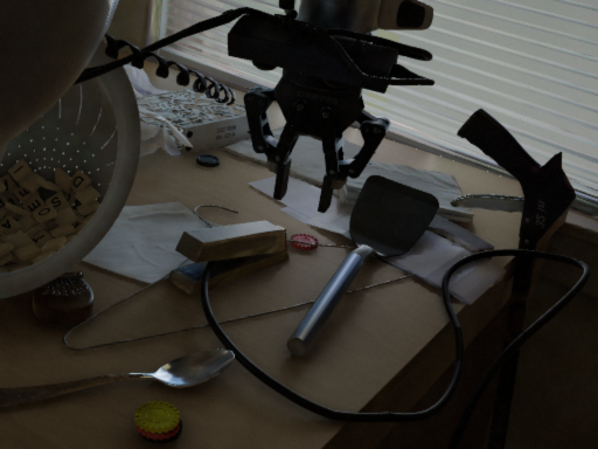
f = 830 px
Checking: how far is the silver metal spoon seen at (201, 372) from my camera right now?

26.6 inches

How far from the camera would you say pixel (227, 297) is?

31.6 inches

Estimate the real-world distance between the black spatula seen at (393, 214) and the white paper seen at (421, 258).

2.9 inches

Is the gap between the camera and the black spatula seen at (393, 214) smaller than 25 inches? (yes/no)

no

How far is pixel (318, 249) from where the picture was taken?

36.4 inches

